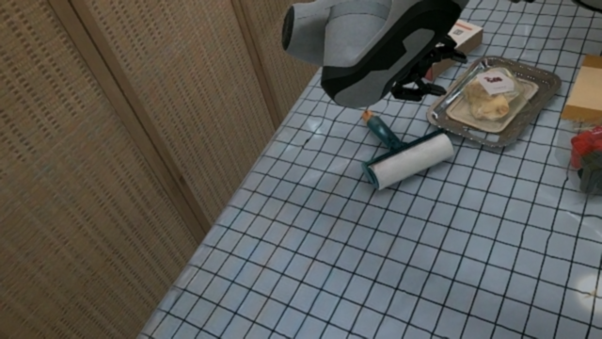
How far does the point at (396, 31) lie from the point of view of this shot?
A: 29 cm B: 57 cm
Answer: B
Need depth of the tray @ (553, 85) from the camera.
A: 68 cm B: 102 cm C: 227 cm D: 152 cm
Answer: B
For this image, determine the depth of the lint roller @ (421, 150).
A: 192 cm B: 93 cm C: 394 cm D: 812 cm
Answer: B
